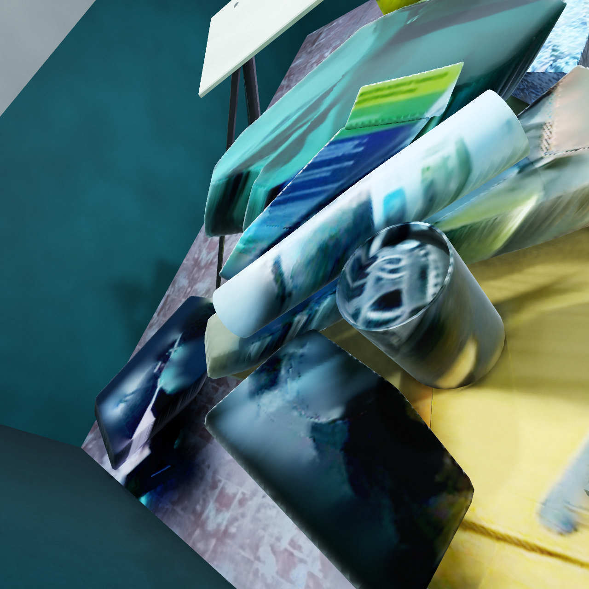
how far away is the rolled white banner at (415, 187) from the camera in this shot
13.7 inches.
Need depth of point (322, 233) from the camera.
15.0 inches from the camera.
depth from camera for point (312, 384)
Looks like 16.2 inches.
